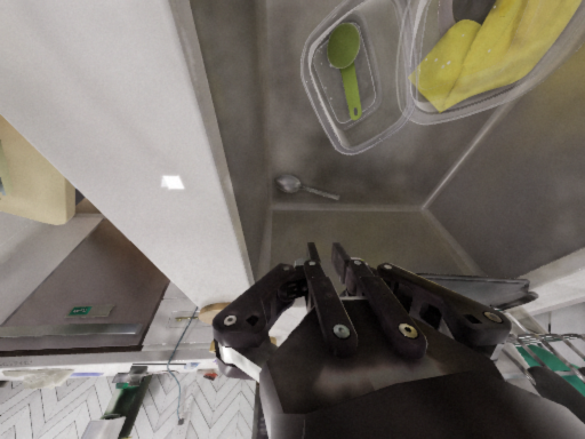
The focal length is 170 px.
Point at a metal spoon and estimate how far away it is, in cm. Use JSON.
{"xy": [295, 184], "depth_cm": 37.0}
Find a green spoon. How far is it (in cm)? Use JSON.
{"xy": [343, 57], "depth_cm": 22.4}
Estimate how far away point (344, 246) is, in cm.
36.0
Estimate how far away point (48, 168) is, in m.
0.29
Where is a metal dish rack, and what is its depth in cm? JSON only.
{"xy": [555, 385], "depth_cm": 14.5}
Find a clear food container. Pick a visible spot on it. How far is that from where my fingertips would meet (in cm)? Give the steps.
Where the fingertips would meet: at (322, 251), depth ≈ 16.8 cm
Clear food container: at (386, 69), depth ≈ 23.2 cm
Forward = object depth - fingertip depth = 23.2 - 16.8 = 6.4 cm
Right of the fingertips ≈ 9.7 cm
Down from the fingertips ≈ -22.9 cm
Straight-line distance = √(forward² + right² + down²) = √(6.4² + 9.7² + (-22.9)²) = 25.7 cm
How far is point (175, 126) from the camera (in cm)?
7.9
